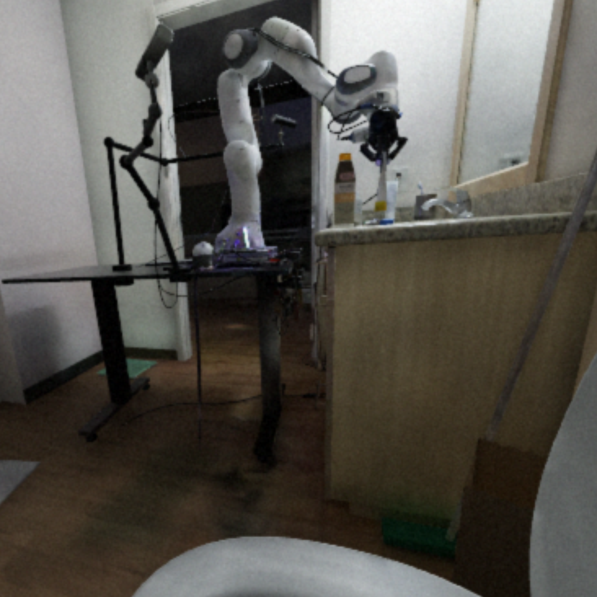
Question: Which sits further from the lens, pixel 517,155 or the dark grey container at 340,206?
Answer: pixel 517,155

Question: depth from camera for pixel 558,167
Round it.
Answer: 4 ft

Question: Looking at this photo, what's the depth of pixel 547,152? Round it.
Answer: 4 ft

